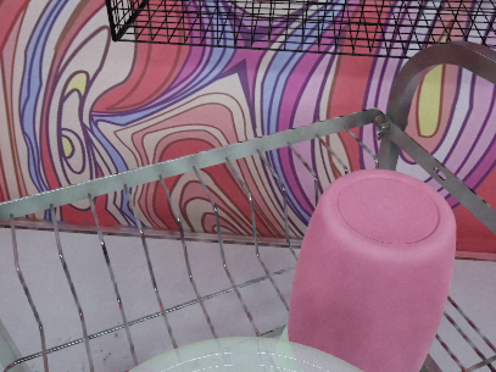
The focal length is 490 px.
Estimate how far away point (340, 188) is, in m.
0.226
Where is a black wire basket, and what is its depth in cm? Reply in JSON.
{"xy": [118, 33], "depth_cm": 37.2}
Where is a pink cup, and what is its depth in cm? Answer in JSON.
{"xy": [361, 293], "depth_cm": 20.8}
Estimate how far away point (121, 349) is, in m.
0.586
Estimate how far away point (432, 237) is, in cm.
20.3
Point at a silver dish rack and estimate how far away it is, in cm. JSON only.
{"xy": [471, 59], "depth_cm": 27.5}
